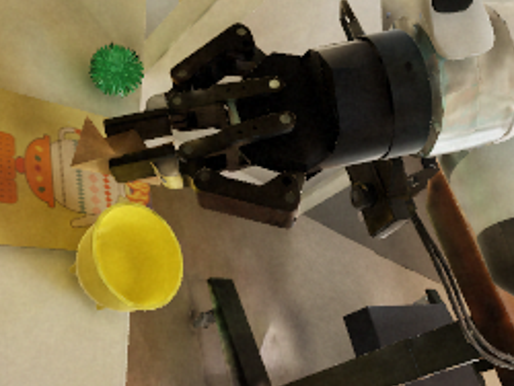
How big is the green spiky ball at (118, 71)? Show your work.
Real size ≈ 3.9 cm
Opposite edges: (90, 64), (143, 78)
Size in the image = √((143 - 90)² + (78 - 64)²) = 55 px
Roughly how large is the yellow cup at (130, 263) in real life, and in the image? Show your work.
Real size ≈ 5.9 cm
Opposite edges: (97, 217), (160, 305)
Size in the image = √((160 - 97)² + (305 - 217)²) = 108 px
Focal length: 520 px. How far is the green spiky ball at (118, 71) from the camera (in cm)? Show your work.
Depth = focal length × real size / size in the image = 520 × 3.9 / 55 = 36.9 cm
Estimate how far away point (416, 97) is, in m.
0.281
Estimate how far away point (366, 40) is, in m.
0.297
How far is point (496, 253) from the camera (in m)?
0.347
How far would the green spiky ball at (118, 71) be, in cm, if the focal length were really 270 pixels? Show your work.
Depth = focal length × real size / size in the image = 270 × 3.9 / 55 = 19.1 cm
